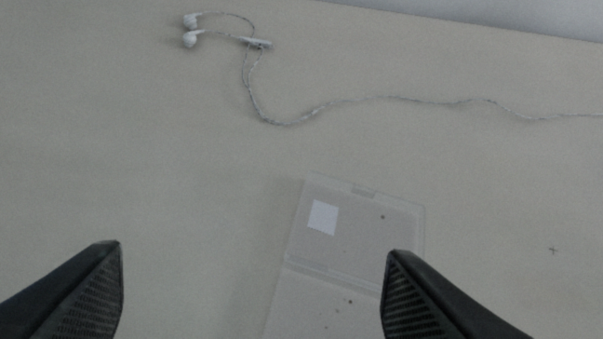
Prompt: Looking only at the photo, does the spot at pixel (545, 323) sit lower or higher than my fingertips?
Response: In the photo, the spot at pixel (545, 323) appears lower than the fingertips.

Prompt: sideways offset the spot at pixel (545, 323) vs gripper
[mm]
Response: The left/right displacement of the spot at pixel (545, 323) relative to the tool tip is 229 millimeters to the right.

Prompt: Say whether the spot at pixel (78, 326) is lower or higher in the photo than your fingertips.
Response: In the photo, the spot at pixel (78, 326) appears lower than the fingertips.

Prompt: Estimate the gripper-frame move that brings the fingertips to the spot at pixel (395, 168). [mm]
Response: The fingertips will meet the spot at pixel (395, 168) after a gripper-frame move of 138 millimeters to the right, 91 millimeters down and 301 millimeters forward.

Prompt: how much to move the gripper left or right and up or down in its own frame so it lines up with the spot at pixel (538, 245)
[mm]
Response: In the end effector's frame, pointing the fingers straight at the spot at pixel (538, 245) calls for a shift of 256 millimeters to the right and 143 millimeters down.

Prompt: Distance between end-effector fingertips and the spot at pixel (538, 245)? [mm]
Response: The spot at pixel (538, 245) lies roughly 379 millimeters from the fingertips.

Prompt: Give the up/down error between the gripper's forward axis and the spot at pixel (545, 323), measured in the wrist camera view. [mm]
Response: The gripper's vertical error to the spot at pixel (545, 323), expressed in its own frame, is 174 millimeters down.

